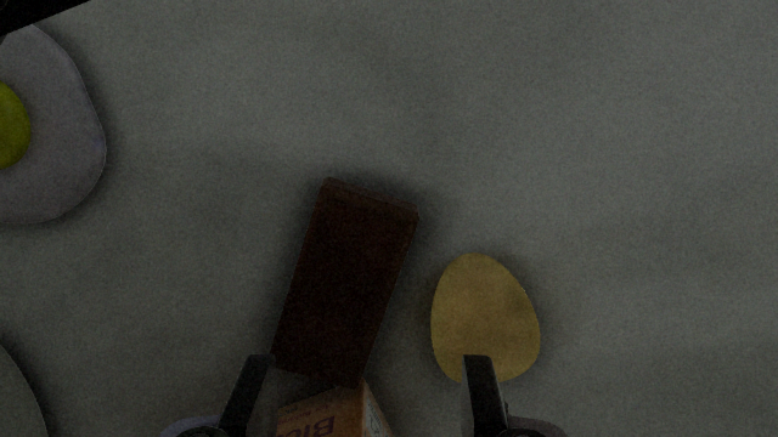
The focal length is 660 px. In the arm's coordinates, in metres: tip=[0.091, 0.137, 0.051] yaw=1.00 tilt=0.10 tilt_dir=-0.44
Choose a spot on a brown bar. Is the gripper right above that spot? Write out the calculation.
Brown bar: pixel (367, 262)
Spot straight below the gripper: (371, 301)
Error right in the image ≈ -0.001 m
Error up in the image ≈ 0.013 m
Image right, in the arm's axes = (cos(yaw), sin(yaw)) = (cos(1.00), sin(1.00)) = (0.540, 0.841)
Image up, in the arm's axes = (-sin(yaw), cos(yaw)) = (-0.841, 0.540)
Move = error right · image right + error up · image up = -0.001 · (0.540, 0.841) + 0.013 · (-0.841, 0.540) = (-0.011, 0.006) m
Target = tip + move = (0.091, 0.137) + (-0.011, 0.006) = (0.080, 0.143) m
Length of the move = √((-0.011)² + 0.006²) = 0.013 m
Lined up (within 0.02 m)? 0.013 < 0.02, so yes
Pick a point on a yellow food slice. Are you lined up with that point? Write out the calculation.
Yellow food slice: pixel (491, 325)
Spot straight below the gripper: (371, 301)
Error right in the image ≈ 0.040 m
Error up in the image ≈ -0.010 m
Image right, in the arm's axes = (cos(yaw), sin(yaw)) = (cos(1.00), sin(1.00)) = (0.540, 0.841)
Image up, in the arm's axes = (-sin(yaw), cos(yaw)) = (-0.841, 0.540)
Move = error right · image right + error up · image up = 0.040 · (0.540, 0.841) + (-0.010) · (-0.841, 0.540) = (0.030, 0.028) m
Target = tip + move = (0.091, 0.137) + (0.030, 0.028) = (0.121, 0.165) m
Length of the move = √(0.030² + 0.028²) = 0.041 m
Lined up (within 0.02 m)? 0.041 ≥ 0.02, so no
